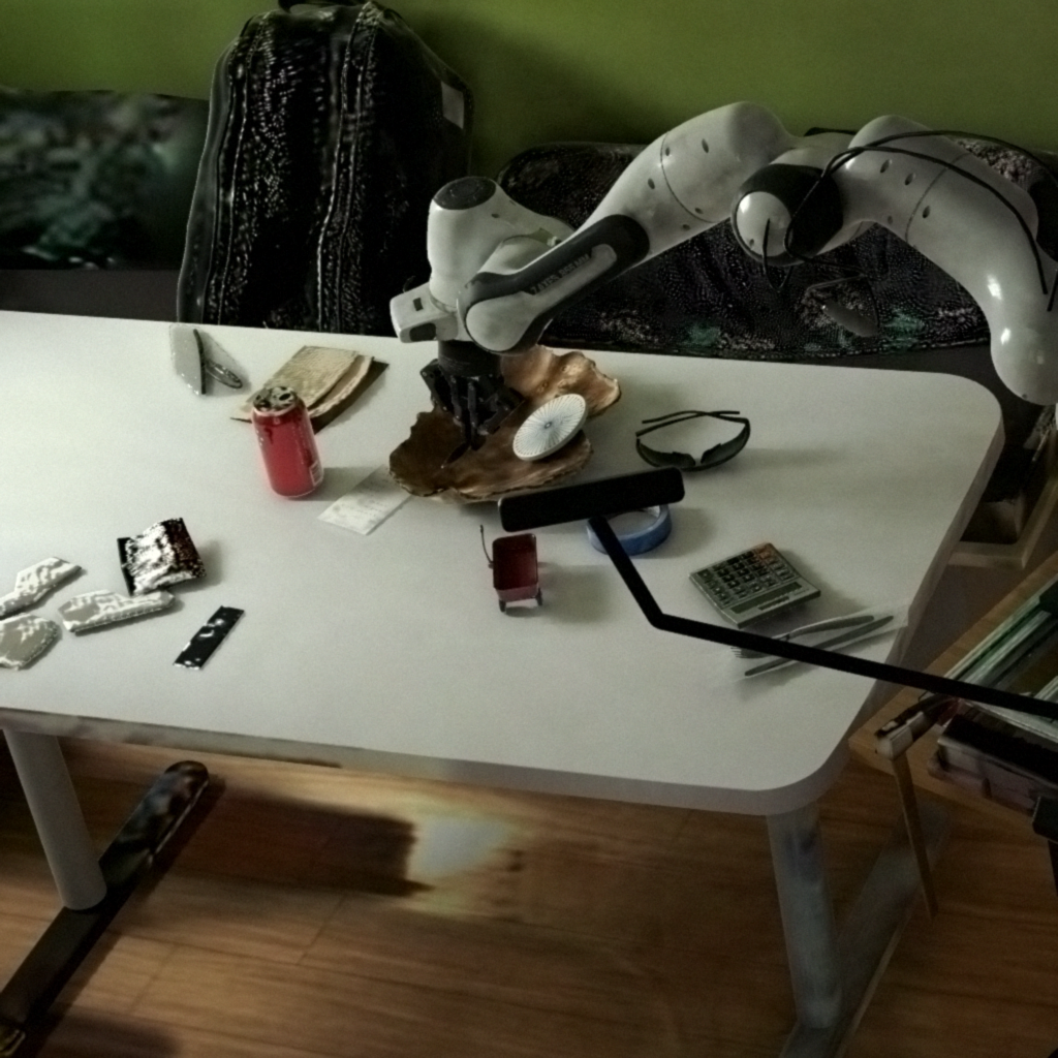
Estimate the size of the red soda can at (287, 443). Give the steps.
Physical span ≈ 13.2 cm
Opposite edges: (272, 387), (301, 495)
Span in the image = √((301 − 272)² + (495 − 387)²) = 112 px
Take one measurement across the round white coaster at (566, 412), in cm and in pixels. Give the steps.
Physical span ≈ 10.3 cm
Opposite edges: (517, 455), (584, 398)
Span in the image = √((584 − 517)² + (455 − 398)²) = 88 px
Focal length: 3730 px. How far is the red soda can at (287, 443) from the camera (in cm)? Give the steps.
Distance from the camera = focal length × physical span / span in the image = 3730 × 13.2 / 112 = 439.6 cm
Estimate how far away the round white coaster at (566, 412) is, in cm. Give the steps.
Distance from the camera = focal length × physical span / span in the image = 3730 × 10.3 / 88 = 436.6 cm
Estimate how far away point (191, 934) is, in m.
4.946
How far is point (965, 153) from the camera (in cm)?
372.5
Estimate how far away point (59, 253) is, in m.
5.351
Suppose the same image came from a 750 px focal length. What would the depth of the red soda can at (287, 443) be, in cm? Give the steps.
Distance from the camera = focal length × physical span / span in the image = 750 × 13.2 / 112 = 88.4 cm
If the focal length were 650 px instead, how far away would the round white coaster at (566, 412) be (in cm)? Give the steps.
Distance from the camera = focal length × physical span / span in the image = 650 × 10.3 / 88 = 76.1 cm
